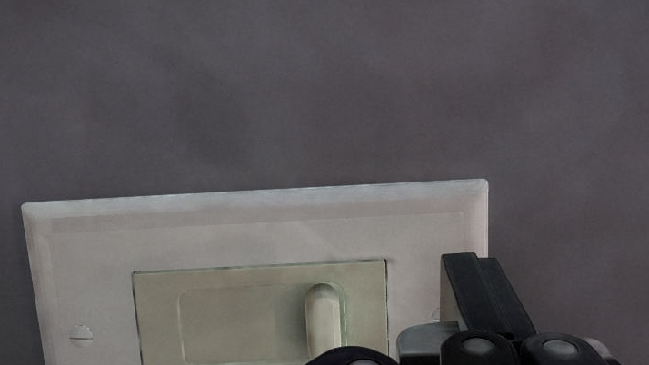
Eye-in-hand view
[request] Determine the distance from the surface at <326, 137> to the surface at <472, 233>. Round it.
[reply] About 2 inches.
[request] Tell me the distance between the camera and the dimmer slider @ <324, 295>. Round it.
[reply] About 8 inches.
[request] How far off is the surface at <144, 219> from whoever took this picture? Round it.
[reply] About 8 inches.
